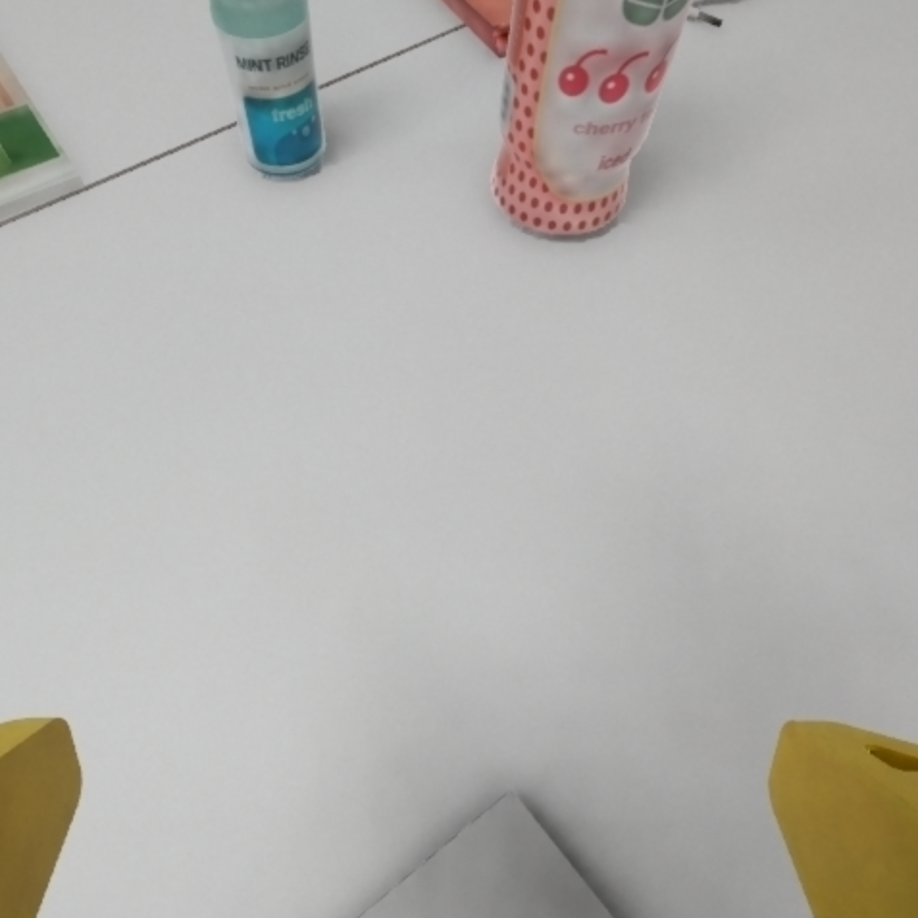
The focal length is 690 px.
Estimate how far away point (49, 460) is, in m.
0.268
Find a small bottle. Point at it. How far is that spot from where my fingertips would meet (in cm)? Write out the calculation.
Where the fingertips would meet: at (416, 751), depth ≈ 9.2 cm
Small bottle: at (281, 118), depth ≈ 31.3 cm
Forward = object depth − fingertip depth = 31.3 − 9.2 = 22.1 cm
Right of the fingertips ≈ -5.7 cm
Down from the fingertips ≈ -19.2 cm
Distance = √(forward² + right² + down²) = √(22.1² + (-5.7)² + (-19.2)²) = 29.8 cm
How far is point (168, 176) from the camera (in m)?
0.345
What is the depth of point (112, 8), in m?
0.417
